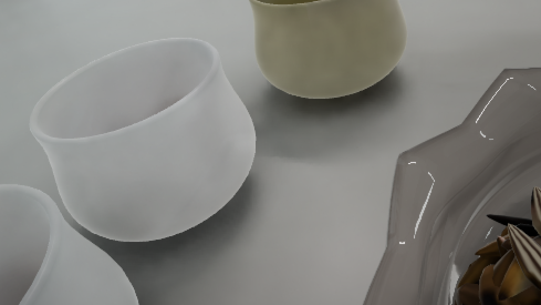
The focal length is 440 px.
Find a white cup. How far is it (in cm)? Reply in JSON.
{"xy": [133, 133], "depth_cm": 13.0}
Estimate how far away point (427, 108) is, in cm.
19.7
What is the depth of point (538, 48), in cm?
21.7
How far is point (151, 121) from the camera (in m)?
0.13
